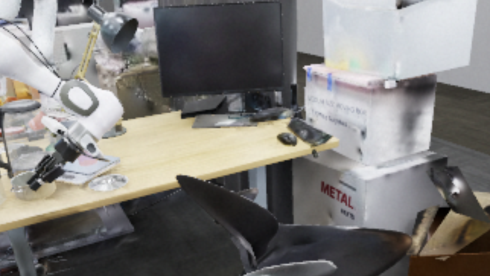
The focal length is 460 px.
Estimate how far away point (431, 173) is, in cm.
166.9
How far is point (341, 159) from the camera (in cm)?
197.3
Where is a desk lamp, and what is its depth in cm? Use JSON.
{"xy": [114, 31], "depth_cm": 159.7}
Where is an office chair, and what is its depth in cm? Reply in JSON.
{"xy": [306, 252], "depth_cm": 158.9}
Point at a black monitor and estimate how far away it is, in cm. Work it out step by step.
Pixel: (197, 38)
Opposite edges: (158, 60), (282, 54)
Span in pixels = √((282 - 158)² + (60 - 54)²) = 124 px
Real span ≈ 50.3 cm
Distance from the camera = focal length · real span / span in pixels = 460 · 50.3 / 124 = 186.6 cm
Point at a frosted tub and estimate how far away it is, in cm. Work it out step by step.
Pixel: (408, 20)
Opposite edges: (324, 26), (476, 7)
Span in pixels = √((476 - 324)² + (26 - 7)²) = 153 px
Real span ≈ 56.0 cm
Distance from the camera = focal length · real span / span in pixels = 460 · 56.0 / 153 = 168.4 cm
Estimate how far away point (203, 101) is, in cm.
222.0
